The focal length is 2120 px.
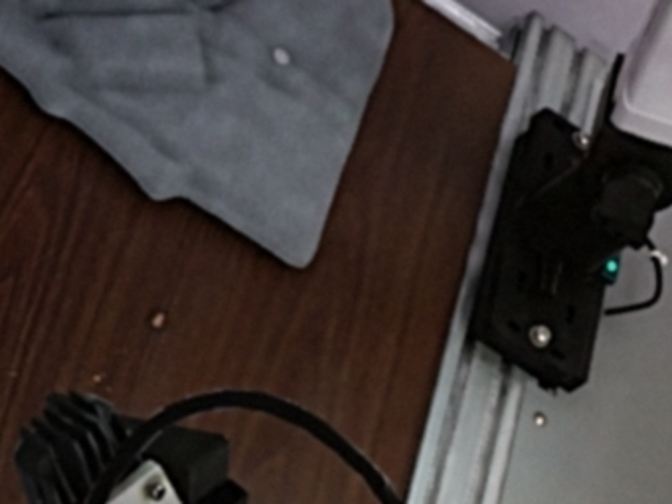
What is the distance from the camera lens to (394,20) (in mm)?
1457

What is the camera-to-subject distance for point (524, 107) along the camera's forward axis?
1.513m

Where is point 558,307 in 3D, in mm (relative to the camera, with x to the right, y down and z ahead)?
(142, 35, 1376)

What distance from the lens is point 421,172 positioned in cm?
140.3

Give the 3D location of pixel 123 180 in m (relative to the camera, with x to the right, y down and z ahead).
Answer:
(-0.126, -0.042, 1.253)

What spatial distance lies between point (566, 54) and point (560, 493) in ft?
1.202

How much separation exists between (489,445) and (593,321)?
0.399 ft

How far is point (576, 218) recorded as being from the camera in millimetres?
1355

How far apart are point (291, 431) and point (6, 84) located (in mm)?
263

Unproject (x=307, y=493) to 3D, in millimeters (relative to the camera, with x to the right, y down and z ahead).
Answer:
(-17, 138, 1225)

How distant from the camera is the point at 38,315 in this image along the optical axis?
117.3 centimetres

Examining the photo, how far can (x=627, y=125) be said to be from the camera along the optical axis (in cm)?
128.0

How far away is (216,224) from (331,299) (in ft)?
0.284

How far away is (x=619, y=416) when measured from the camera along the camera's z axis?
4.594ft

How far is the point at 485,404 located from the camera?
1342mm

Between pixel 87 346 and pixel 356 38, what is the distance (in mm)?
325

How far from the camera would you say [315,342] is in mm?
1281

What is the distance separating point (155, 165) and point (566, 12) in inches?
16.94
